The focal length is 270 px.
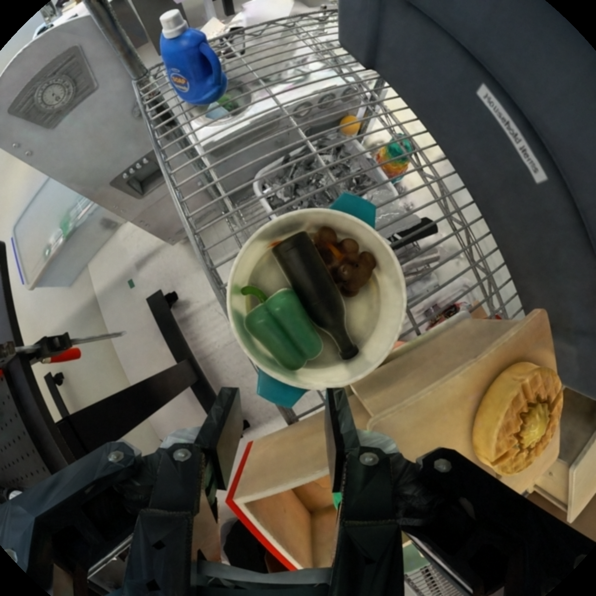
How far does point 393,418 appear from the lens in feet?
0.405

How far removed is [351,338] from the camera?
0.230m

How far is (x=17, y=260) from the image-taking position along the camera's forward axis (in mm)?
691

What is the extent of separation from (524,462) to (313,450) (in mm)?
144

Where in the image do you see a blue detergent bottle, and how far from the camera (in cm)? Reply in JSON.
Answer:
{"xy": [193, 62], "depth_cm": 17.2}

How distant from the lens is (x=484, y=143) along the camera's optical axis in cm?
16.3

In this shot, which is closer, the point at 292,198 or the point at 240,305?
the point at 240,305

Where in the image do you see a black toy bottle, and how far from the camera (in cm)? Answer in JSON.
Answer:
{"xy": [297, 267], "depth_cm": 19.5}

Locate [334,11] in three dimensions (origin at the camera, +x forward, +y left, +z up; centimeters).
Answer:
(25.8, -6.1, 48.2)

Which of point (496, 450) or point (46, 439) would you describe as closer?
point (496, 450)

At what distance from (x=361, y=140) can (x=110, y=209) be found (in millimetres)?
764

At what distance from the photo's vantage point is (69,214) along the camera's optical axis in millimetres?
710

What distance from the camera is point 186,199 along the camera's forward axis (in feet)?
0.786

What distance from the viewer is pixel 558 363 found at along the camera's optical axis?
0.591ft

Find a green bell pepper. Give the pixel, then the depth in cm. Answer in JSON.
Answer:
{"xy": [270, 317], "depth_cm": 18.7}

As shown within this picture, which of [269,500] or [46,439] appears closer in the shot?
[269,500]

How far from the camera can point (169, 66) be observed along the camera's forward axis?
17.9cm

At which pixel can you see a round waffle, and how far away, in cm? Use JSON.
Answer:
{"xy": [513, 442], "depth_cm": 10.0}

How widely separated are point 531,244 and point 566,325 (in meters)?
0.088

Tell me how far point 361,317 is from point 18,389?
0.423 m

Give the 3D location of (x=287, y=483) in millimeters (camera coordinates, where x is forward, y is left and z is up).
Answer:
(132, 6, -111)
